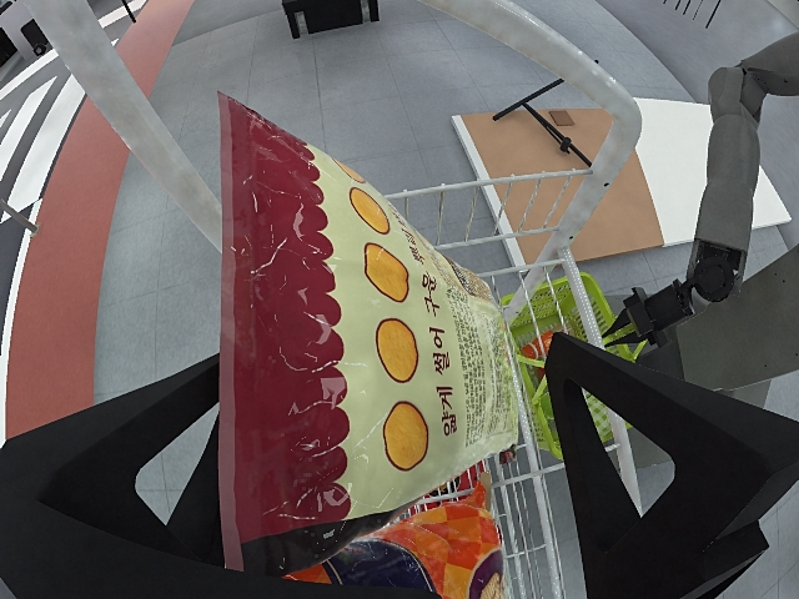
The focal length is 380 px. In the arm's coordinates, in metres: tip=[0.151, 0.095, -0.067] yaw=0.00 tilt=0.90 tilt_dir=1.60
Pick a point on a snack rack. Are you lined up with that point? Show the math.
Snack rack: pixel (591, 190)
Spot straight below the gripper: (402, 362)
Offset right in the image ~ 0.131 m
Offset up in the image ~ 0.131 m
Image right, in the arm's axes = (cos(yaw), sin(yaw)) = (cos(0.00), sin(0.00)) = (1.000, 0.000)
Image up, in the arm's axes = (-sin(yaw), cos(yaw)) = (0.000, 1.000)
Move = offset right * image right + offset up * image up = 0.131 * (1.000, 0.000) + 0.131 * (0.000, 1.000) = (0.131, 0.131) m
Goal = tip + move = (0.151, 0.095) + (0.131, 0.131) = (0.282, 0.226) m
Distance to move = sqrt(0.131**2 + 0.131**2) = 0.185 m
Lined up (within 0.02 m)? 0.185 >= 0.02, so no
